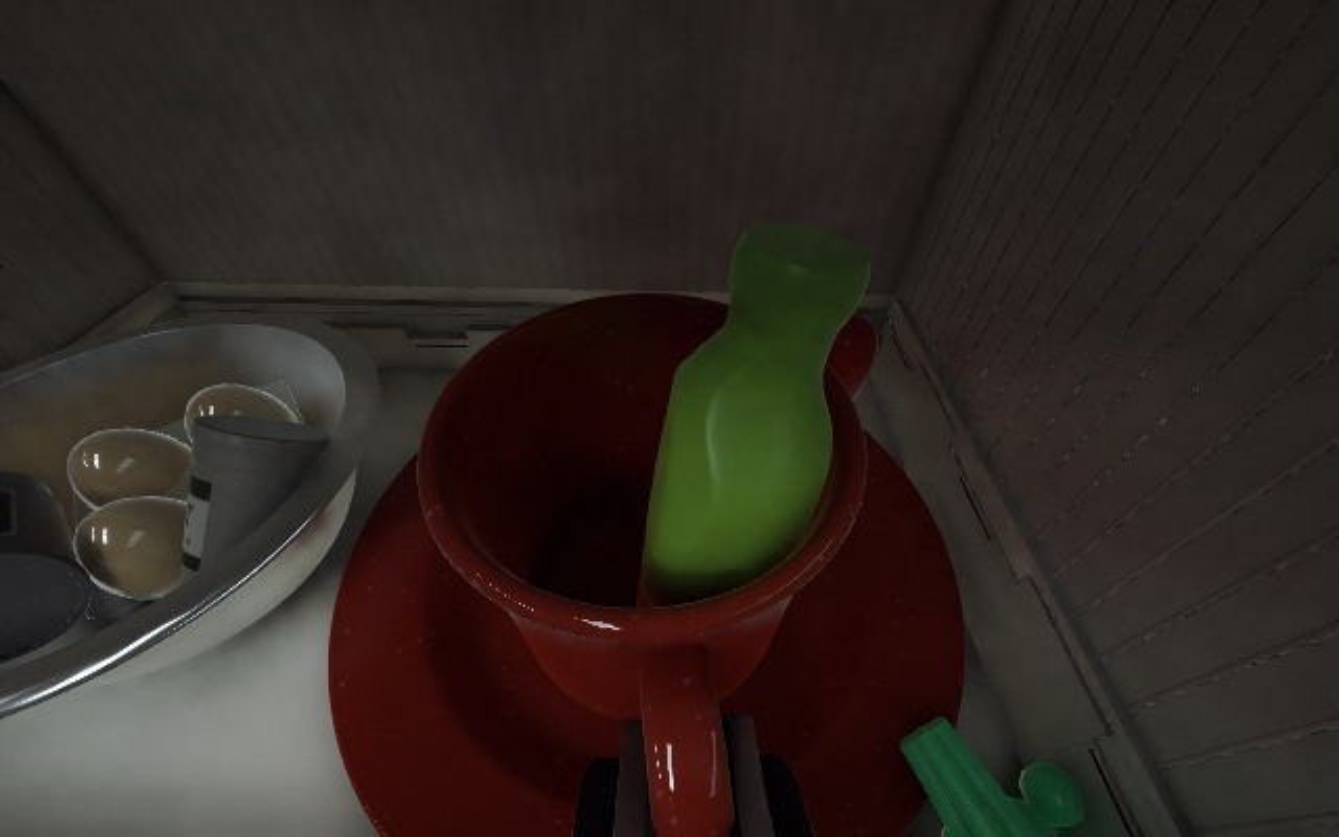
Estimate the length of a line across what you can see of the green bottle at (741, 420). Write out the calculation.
Physical span ~ 2.9 cm
Endpoints: (667, 405), (832, 440)
Apparent span = sqrt((832 - 667)**2 + (440 - 405)**2) = 169 px
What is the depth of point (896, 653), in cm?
18.7
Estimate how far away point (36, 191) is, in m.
0.242
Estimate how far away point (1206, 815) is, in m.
0.119
